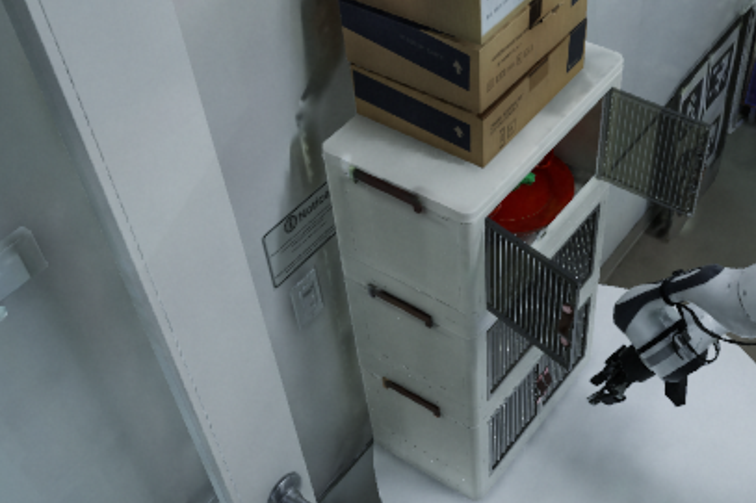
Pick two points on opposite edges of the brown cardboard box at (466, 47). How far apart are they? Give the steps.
Physical size ≈ 33.5 cm
Endpoints: (347, 60), (562, 38)
Size in pixels = √((562 - 347)² + (60 - 38)²) = 216 px
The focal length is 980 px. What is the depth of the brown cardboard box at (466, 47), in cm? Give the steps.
Distance = focal length · physical size / size in pixels = 980 · 33.5 / 216 = 152.0 cm
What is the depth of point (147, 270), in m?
1.229
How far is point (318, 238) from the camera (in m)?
1.780
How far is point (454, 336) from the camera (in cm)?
165.9
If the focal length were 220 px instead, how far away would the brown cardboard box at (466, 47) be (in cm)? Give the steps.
Distance = focal length · physical size / size in pixels = 220 · 33.5 / 216 = 34.1 cm
